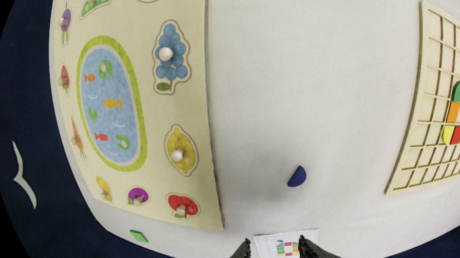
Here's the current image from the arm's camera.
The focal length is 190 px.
the peg puzzle board located at (105, 90) fingertip range	8 in.
TCP centering move for the grape puzzle inset located at (171, 70)	Left 3 in / up 5 in.
pixel (408, 39) left or right of hand	Right.
alignment offset from the gripper axis to the wooden grid board located at (423, 135)	Right 7 in / up 3 in.
pixel (286, 249) fingertip range	5 in.
